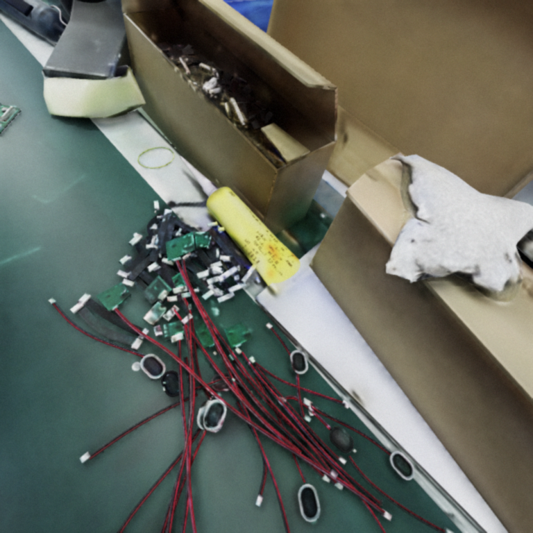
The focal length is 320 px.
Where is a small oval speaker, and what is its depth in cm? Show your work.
Pixel: (212, 414)
Edge pixels: (205, 411), (224, 418)
Span in pixels = √((224 − 205)² + (418 − 411)²) = 20 px
Actual span ≈ 1.3 cm
Depth = focal length × actual span / span in pixels = 320 × 1.3 / 20 = 20.8 cm
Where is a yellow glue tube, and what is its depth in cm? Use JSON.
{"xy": [274, 253], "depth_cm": 27.5}
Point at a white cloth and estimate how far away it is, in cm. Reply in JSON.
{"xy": [430, 235], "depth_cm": 16.4}
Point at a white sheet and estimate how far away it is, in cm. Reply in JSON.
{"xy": [374, 385], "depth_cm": 23.6}
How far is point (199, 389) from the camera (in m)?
0.214
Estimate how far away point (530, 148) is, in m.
0.233
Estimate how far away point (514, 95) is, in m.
0.225
